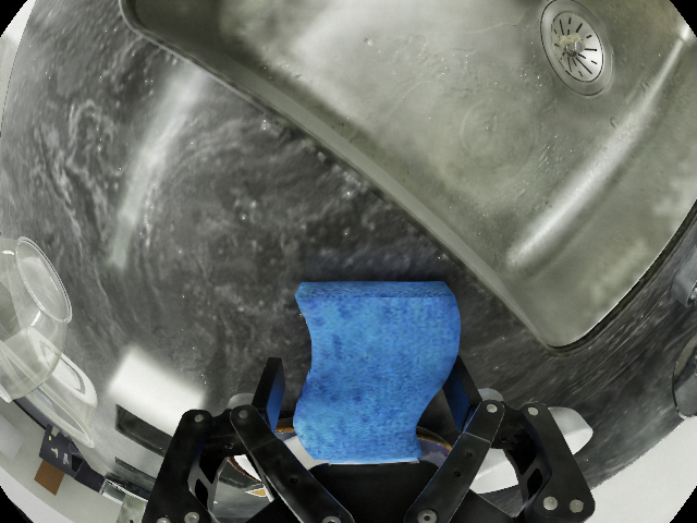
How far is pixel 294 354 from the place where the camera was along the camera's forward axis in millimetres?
164

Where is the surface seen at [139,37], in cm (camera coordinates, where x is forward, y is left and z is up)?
(7.5, 9.3, 10.0)

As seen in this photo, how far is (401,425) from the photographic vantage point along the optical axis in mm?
136

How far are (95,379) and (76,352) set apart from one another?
4.5cm

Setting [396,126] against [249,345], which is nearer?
[249,345]

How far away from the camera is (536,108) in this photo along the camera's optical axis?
214mm

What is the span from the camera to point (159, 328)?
15.9cm

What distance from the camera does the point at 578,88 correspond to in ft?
0.642

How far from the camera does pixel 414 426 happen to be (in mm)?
137

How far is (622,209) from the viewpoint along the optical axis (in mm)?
191

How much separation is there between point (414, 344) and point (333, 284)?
46mm

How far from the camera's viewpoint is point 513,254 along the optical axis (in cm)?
28.0

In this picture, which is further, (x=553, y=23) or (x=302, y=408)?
(x=553, y=23)

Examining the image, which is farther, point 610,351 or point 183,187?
point 610,351

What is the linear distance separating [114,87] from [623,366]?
1.556 feet

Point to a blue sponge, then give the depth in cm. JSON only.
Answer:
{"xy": [378, 331], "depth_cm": 12.0}

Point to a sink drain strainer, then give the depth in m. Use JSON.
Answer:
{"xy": [567, 37], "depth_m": 0.180}

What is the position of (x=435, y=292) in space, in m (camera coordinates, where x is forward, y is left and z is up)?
(0.121, -0.038, -0.014)

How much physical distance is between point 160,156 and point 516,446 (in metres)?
0.204
